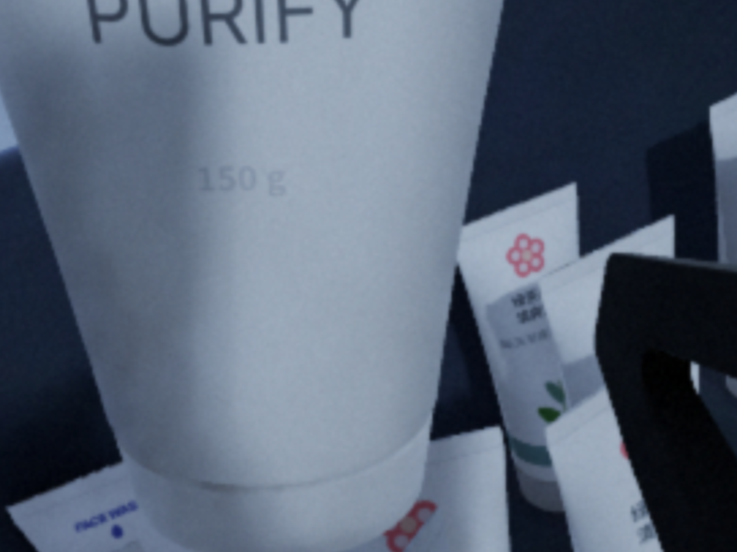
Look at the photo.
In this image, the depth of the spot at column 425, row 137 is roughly 9 centimeters.
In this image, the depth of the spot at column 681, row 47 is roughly 36 centimeters.
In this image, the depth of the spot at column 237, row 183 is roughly 8 centimeters.
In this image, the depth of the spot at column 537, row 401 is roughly 33 centimeters.
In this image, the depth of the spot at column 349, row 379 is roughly 10 centimeters.
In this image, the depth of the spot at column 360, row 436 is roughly 11 centimeters.
